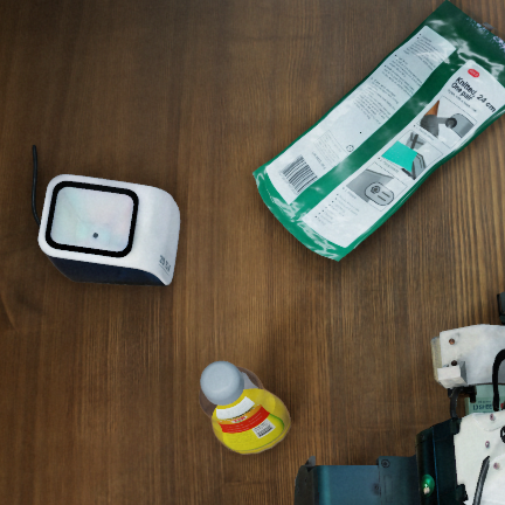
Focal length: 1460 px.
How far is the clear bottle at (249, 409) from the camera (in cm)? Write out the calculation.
Physical span ≈ 6.5 cm
Edges: (212, 431), (273, 395)
Span in the image = sqrt((273 - 212)^2 + (431 - 395)^2) = 71 px
Distance from the camera = focal length * physical span / span in the image = 1460 * 6.5 / 71 = 133.7 cm
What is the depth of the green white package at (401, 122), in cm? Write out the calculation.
Physical span ≈ 29.8 cm
Edges: (285, 227), (502, 32)
Span in the image = sqrt((502 - 285)^2 + (227 - 32)^2) = 292 px
Distance from the camera = focal length * physical span / span in the image = 1460 * 29.8 / 292 = 149.0 cm
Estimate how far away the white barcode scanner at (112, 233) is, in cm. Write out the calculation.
Physical span ≈ 13.6 cm
Edges: (41, 223), (177, 243)
Span in the image = sqrt((177 - 41)^2 + (243 - 223)^2) = 137 px
Distance from the camera = focal length * physical span / span in the image = 1460 * 13.6 / 137 = 144.9 cm
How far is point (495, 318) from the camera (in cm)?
138.7
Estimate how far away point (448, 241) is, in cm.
142.6
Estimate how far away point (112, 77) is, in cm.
155.9
